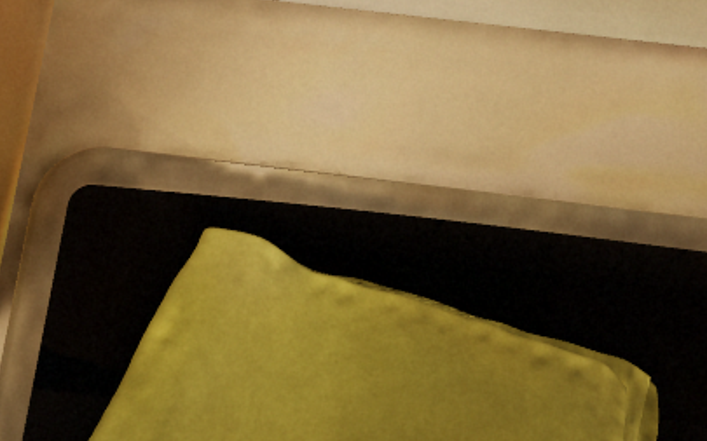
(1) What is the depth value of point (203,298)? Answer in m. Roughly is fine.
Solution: About 0.18 m.
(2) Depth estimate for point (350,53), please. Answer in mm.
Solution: Looks like 210 mm.
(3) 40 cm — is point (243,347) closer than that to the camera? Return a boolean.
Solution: True
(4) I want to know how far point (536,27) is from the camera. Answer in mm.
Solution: I'd estimate 209 mm.
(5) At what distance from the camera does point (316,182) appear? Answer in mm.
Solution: 199 mm, roughly.
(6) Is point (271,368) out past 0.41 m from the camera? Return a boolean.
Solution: False
